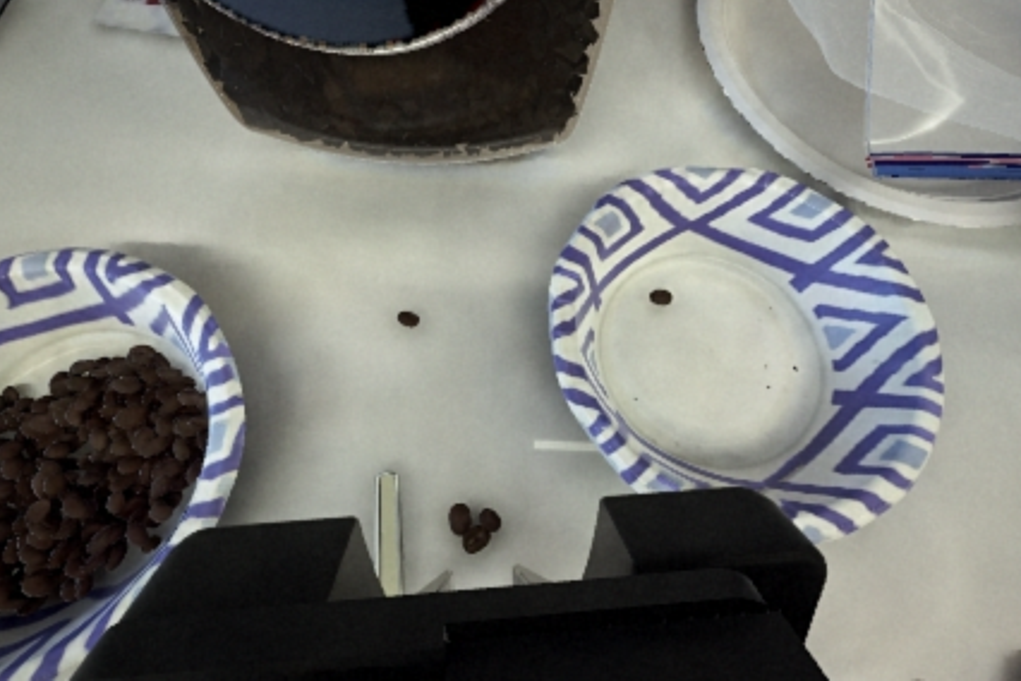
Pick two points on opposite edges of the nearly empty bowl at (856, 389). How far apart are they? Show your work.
Real span ~ 14.9 cm
Edges: (549, 287), (944, 401)
Span in pixels = sqrt((944 - 549)**2 + (401 - 287)**2) = 411 px
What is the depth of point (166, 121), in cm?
23.5
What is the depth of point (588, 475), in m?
0.19
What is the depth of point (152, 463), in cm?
17.5
